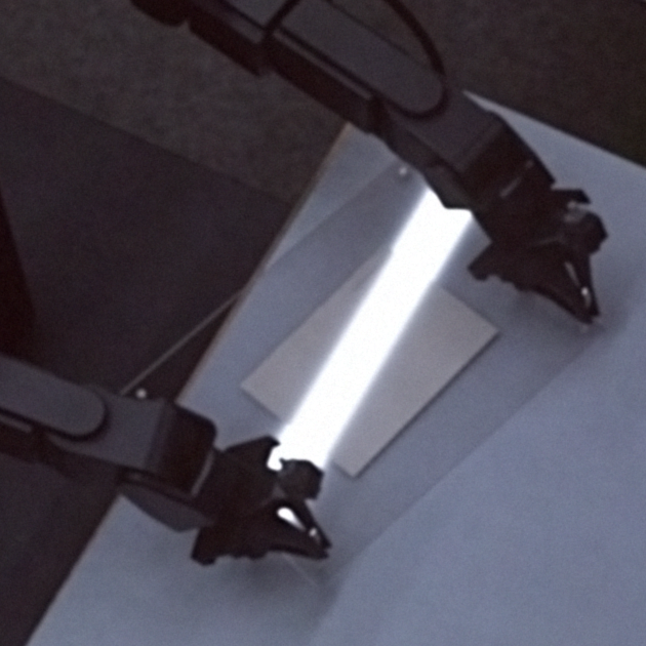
distance from camera to the spot at pixel <305, 172>?
Answer:
3.21 meters.
How far is the spot at pixel <196, 271> from me, looking through this camera?
Answer:
2.86 meters.
Please tell me the depth of the spot at pixel <345, 598> as seen from the camera.
Answer:
2.31 meters.
Is the distance from the camera to the spot at pixel <540, 143> greater than the distance to the spot at pixel <101, 210>?
Answer:
Nope.
The spot at pixel <529, 527> — depth?
Answer:
2.33 meters.
How far is the spot at pixel <487, 167> from me, looking through this camera?
Answer:
2.30 meters.
